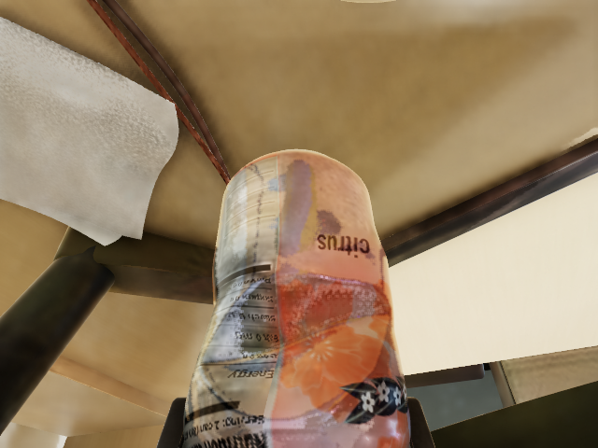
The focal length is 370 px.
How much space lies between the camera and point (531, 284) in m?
0.325

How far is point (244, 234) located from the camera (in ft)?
0.420

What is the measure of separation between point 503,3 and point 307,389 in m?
0.175

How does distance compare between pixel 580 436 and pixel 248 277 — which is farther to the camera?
pixel 580 436

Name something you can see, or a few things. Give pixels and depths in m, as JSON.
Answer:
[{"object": "reddish-brown cable", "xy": [178, 113], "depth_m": 0.186}, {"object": "keyboard cable", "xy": [135, 28], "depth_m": 0.161}, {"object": "pink soda can", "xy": [270, 320], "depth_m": 0.109}]

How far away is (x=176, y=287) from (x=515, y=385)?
101.2 cm

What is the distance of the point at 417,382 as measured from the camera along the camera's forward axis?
1649mm

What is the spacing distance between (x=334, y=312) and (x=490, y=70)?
149 mm

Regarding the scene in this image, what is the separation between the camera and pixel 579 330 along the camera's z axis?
394 millimetres

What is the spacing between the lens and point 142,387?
516 millimetres

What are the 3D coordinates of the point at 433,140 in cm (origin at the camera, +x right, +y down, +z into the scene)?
(7.7, -4.8, 21.3)

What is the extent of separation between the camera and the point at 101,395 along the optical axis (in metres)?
0.479

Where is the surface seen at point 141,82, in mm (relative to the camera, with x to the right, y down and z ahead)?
(-79, -71, 186)

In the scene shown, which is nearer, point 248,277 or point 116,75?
point 248,277

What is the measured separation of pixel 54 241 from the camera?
27.8cm

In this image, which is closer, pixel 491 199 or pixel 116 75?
pixel 116 75

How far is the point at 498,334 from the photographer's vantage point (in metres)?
0.399

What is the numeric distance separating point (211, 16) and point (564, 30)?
0.160 m
